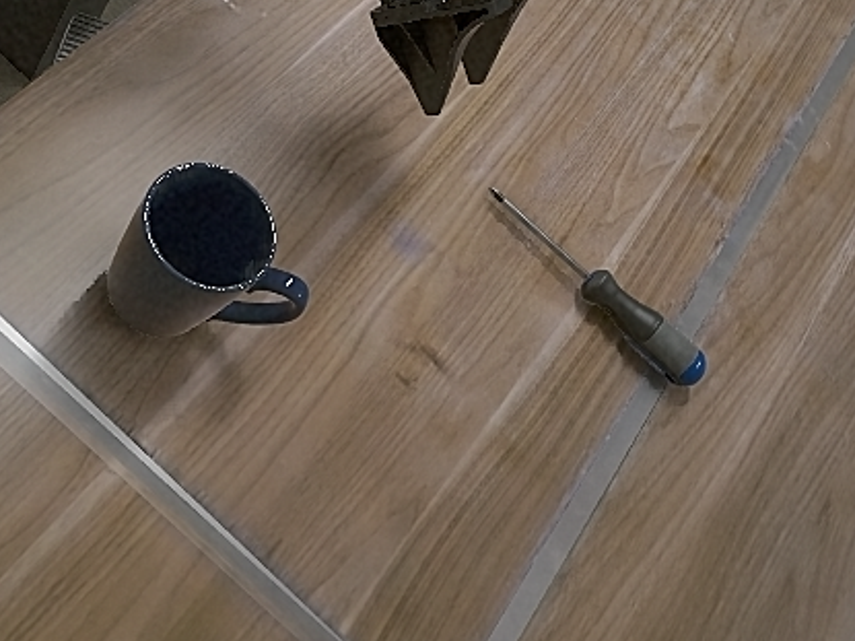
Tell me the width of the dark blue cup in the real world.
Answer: The dark blue cup is roughly 0.102 m across.
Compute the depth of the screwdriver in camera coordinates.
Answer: The screwdriver has a depth from the camera of 1.003 m.
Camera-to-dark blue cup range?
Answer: The estimated depth of the dark blue cup from the camera is 0.875 m.
